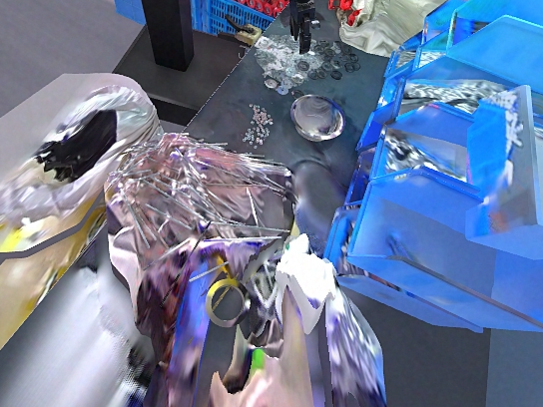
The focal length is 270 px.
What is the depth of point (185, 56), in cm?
133.5
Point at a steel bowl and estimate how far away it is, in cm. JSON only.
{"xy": [327, 121], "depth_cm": 96.9}
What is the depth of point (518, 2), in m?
0.74
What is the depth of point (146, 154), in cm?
78.5
